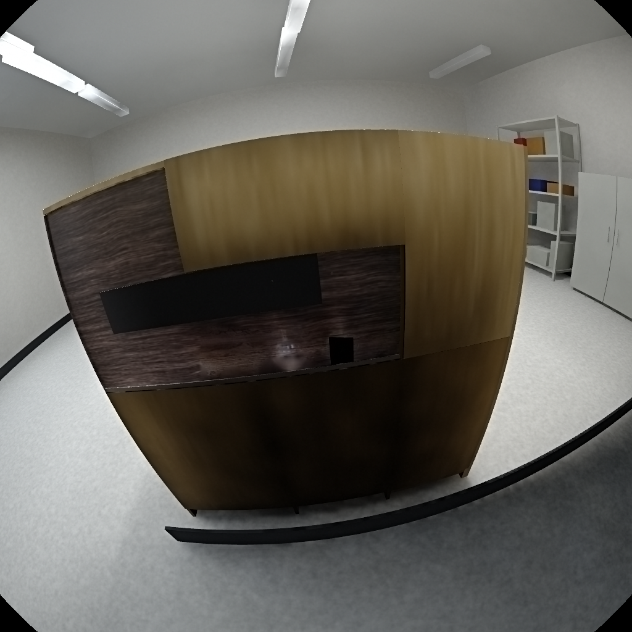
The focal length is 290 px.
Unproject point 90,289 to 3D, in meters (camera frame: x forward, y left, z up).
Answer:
(0.454, 0.448, 0.052)

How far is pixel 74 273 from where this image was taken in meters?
0.435

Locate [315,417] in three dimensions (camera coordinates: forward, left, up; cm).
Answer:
(61.8, 0.1, -22.6)

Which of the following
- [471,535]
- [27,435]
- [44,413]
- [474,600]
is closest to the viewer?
[474,600]

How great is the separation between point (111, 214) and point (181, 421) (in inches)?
18.41

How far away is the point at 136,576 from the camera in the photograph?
0.538m

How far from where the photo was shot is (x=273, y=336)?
0.532 meters

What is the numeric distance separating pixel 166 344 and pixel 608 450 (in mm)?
1618

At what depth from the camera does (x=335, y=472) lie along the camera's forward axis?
2.342 feet

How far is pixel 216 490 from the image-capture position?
2.350ft

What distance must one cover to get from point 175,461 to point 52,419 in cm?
145.0

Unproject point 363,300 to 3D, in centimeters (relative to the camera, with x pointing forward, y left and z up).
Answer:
(52.0, -8.5, 2.8)

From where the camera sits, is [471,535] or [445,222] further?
[471,535]

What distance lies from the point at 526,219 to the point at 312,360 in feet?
1.790

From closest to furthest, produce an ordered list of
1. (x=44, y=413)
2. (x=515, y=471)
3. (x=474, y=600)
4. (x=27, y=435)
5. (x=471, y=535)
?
(x=474, y=600) → (x=471, y=535) → (x=515, y=471) → (x=27, y=435) → (x=44, y=413)

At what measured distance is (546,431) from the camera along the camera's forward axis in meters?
0.901

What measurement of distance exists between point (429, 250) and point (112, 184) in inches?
22.81

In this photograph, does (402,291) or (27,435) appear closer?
(402,291)

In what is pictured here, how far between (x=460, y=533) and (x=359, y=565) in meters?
0.327

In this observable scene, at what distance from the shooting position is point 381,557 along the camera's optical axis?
63.4cm

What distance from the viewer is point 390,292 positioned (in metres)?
0.519

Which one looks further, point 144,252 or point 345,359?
point 345,359

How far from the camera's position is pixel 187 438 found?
61.8 centimetres
